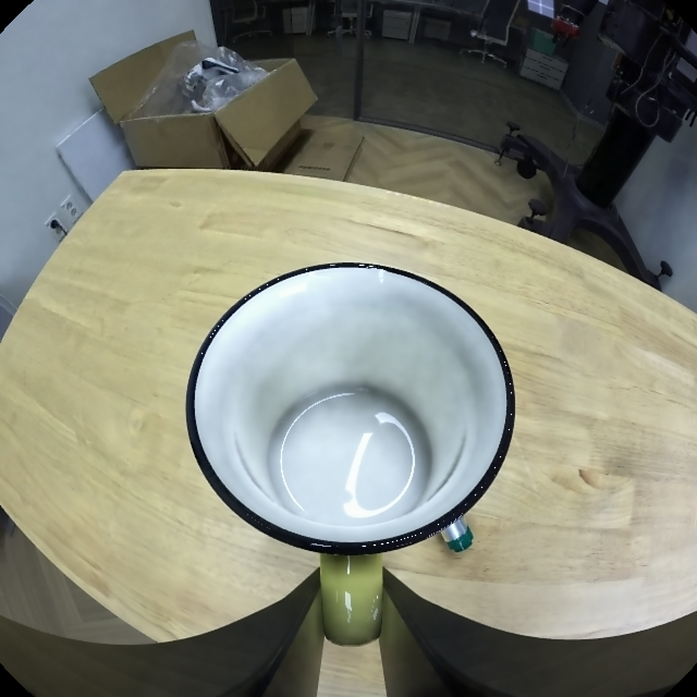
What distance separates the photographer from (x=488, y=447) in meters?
0.079

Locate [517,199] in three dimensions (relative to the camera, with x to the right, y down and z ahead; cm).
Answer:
(88.4, -77.6, 140.7)

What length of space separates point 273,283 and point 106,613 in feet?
4.266

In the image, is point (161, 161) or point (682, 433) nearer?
point (682, 433)

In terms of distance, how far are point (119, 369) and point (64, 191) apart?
1.405m

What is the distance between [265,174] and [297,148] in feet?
4.784

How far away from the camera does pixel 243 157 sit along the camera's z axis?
1.147m

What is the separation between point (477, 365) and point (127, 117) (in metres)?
1.721

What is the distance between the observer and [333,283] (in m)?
0.118

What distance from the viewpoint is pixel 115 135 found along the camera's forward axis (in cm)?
100.6

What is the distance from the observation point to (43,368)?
0.813 ft

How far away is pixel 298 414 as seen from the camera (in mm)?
162

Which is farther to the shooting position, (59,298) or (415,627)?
(59,298)

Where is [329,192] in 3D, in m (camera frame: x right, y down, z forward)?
(-0.022, -0.184, 0.351)

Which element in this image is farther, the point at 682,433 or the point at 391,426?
the point at 682,433

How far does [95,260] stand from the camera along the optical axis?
1.021 ft

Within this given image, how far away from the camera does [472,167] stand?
1512 mm
